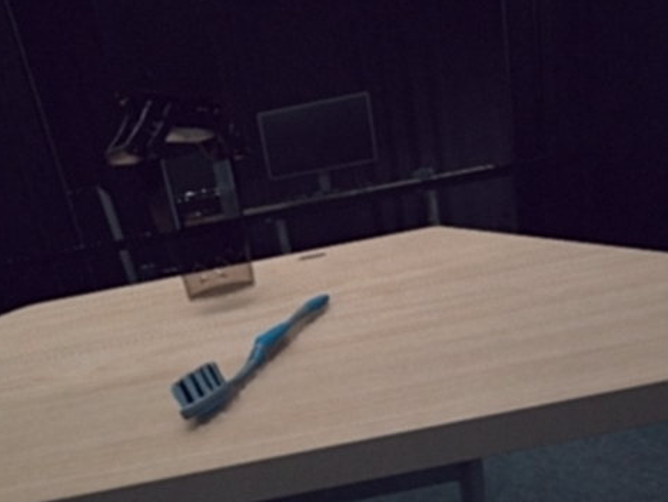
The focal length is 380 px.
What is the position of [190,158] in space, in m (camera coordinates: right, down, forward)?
(-0.789, -0.487, 2.043)

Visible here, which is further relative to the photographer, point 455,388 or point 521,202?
point 521,202

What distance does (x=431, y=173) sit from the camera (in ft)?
4.938

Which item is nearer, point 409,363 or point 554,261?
point 409,363

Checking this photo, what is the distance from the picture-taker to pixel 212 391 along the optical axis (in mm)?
164

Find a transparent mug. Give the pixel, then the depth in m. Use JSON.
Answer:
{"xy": [198, 256], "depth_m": 0.339}

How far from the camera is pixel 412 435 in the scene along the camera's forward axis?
0.133 m

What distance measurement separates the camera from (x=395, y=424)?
0.137m

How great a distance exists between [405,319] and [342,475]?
5.15 inches

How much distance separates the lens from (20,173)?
1.515 meters

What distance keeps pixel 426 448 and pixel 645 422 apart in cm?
8.1

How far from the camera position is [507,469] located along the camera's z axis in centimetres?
93.1

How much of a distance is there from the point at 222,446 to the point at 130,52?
0.314 m

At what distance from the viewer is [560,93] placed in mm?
1371

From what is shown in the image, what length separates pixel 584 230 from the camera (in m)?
1.555

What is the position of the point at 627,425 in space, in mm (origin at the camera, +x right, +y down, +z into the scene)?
(107, 65, 142)

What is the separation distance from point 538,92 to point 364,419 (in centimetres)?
164.1

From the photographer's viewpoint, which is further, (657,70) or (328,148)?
(328,148)
